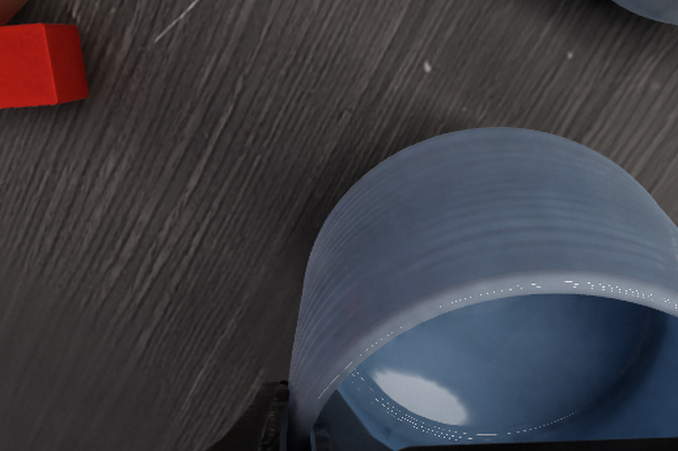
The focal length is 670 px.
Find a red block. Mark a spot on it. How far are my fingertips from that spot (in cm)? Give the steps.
Where the fingertips would meet: pixel (298, 378), depth ≈ 14.0 cm
Red block: pixel (49, 73), depth ≈ 19.9 cm
Forward = object depth − fingertip depth = 19.9 − 14.0 = 5.9 cm
Right of the fingertips ≈ -7.7 cm
Down from the fingertips ≈ -7.8 cm
Distance = √(forward² + right² + down²) = √(5.9² + (-7.7)² + (-7.8)²) = 12.4 cm
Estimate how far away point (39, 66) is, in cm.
19.8
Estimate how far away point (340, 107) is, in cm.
22.3
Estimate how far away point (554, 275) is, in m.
0.098
